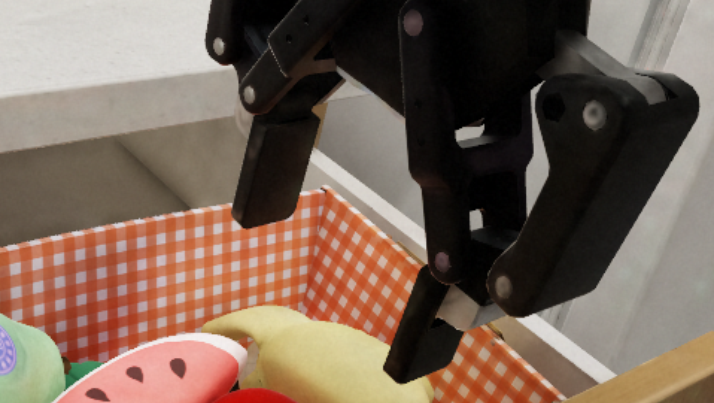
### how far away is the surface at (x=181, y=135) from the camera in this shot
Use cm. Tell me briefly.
Roughly 69.5 centimetres.

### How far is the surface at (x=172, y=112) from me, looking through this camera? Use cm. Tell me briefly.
Maybe 50.9 centimetres.

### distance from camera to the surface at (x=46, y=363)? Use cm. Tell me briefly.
It's about 41.5 centimetres away.

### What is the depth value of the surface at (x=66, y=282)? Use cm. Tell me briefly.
Around 46.1 centimetres.

